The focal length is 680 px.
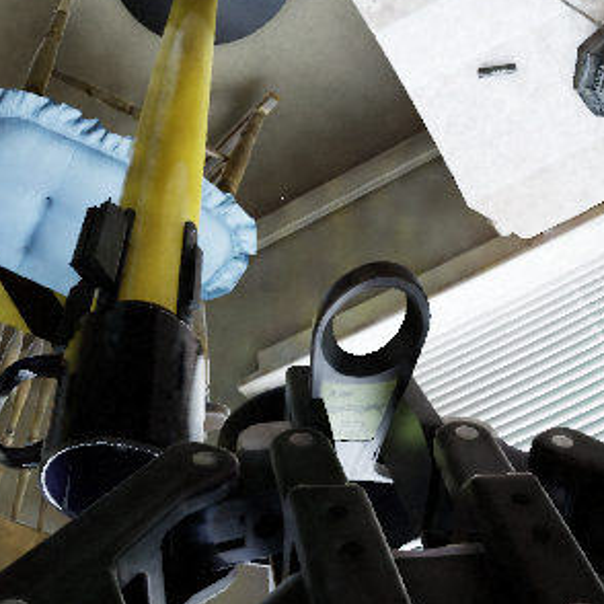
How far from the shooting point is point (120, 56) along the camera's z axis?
1269 mm

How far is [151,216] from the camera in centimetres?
43.9

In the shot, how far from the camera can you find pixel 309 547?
0.087 meters

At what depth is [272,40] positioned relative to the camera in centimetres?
128.2

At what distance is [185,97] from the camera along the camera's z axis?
1.940 ft

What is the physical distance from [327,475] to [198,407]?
0.788 ft

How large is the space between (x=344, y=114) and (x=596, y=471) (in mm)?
1363

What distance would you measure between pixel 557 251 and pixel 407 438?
977 millimetres

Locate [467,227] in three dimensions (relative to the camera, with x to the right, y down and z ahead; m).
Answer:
(0.298, -0.134, 1.203)

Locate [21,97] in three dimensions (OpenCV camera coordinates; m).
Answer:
(-0.383, -0.288, 0.863)

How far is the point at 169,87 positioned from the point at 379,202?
832 millimetres

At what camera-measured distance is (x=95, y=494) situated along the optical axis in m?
0.349

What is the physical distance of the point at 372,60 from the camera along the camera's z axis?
52.40 inches

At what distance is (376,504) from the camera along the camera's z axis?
25.4 centimetres
